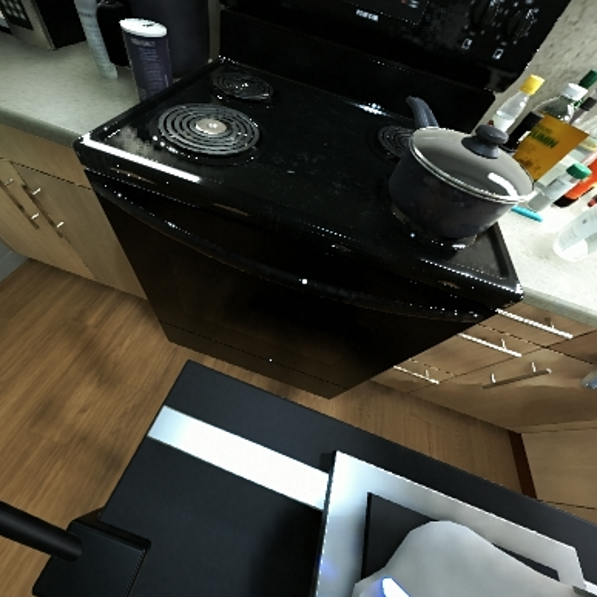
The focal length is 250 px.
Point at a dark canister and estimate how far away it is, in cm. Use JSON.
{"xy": [151, 74], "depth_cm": 55.7}
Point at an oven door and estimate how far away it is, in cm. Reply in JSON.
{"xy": [300, 298], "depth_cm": 55.3}
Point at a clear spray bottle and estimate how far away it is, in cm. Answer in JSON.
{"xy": [579, 246], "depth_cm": 51.4}
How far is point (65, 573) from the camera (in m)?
0.193
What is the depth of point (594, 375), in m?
0.604
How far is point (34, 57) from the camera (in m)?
0.650
